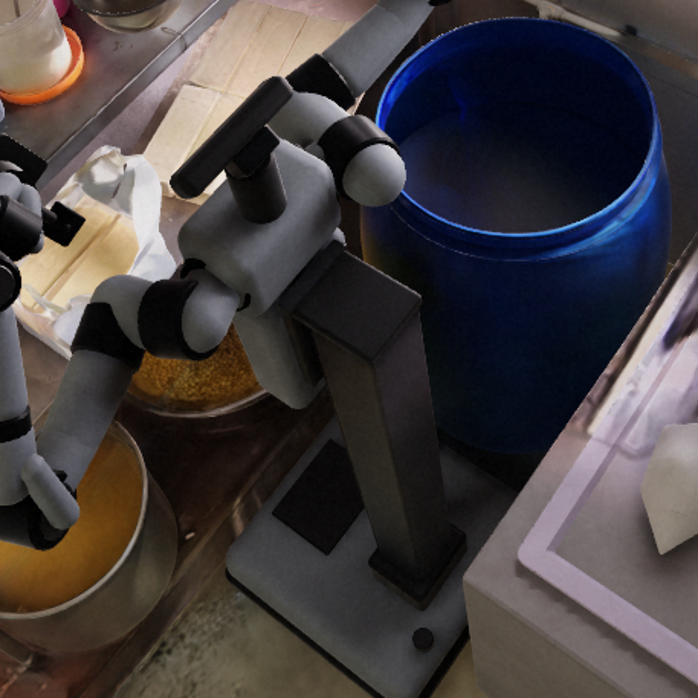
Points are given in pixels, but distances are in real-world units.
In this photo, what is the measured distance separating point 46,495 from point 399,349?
464mm

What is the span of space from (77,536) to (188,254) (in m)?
1.057

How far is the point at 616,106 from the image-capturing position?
213.3cm

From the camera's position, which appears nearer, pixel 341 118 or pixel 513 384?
pixel 341 118

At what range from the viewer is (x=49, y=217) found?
1.285 metres

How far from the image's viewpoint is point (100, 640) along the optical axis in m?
2.319

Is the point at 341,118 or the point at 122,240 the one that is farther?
the point at 122,240

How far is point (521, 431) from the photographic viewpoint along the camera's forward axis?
2.330 meters

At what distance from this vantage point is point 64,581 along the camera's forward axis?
7.219 ft

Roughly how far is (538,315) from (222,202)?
749 mm

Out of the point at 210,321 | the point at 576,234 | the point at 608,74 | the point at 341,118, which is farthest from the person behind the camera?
the point at 608,74

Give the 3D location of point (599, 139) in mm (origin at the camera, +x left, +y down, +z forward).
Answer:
(-496, -413, 2217)

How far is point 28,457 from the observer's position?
1.224 m

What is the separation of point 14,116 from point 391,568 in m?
1.130

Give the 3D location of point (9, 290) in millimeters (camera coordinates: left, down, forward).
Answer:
(345, -59, 1150)

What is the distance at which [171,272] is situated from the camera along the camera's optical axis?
1.959m

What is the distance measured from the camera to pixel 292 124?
4.749 feet
